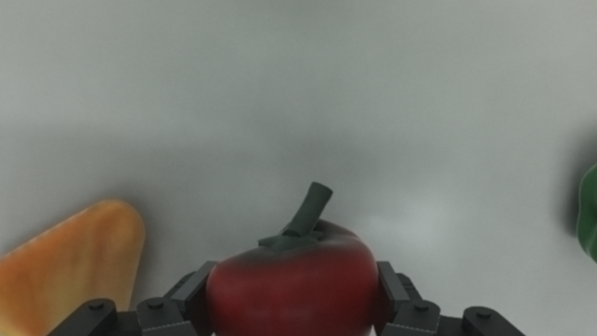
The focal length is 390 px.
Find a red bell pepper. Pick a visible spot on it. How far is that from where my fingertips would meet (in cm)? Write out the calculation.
Where the fingertips would meet: pixel (296, 284), depth ≈ 15.3 cm
Red bell pepper: pixel (272, 295), depth ≈ 11.2 cm
Forward = object depth - fingertip depth = 11.2 - 15.3 = -4.1 cm
Right of the fingertips ≈ -0.5 cm
Down from the fingertips ≈ -0.3 cm
Total distance = √(forward² + right² + down²) = √((-4.1)² + (-0.5)² + (-0.3)²) = 4.1 cm
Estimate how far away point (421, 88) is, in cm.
18.2
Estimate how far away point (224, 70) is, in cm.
17.8
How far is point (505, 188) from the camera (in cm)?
19.8
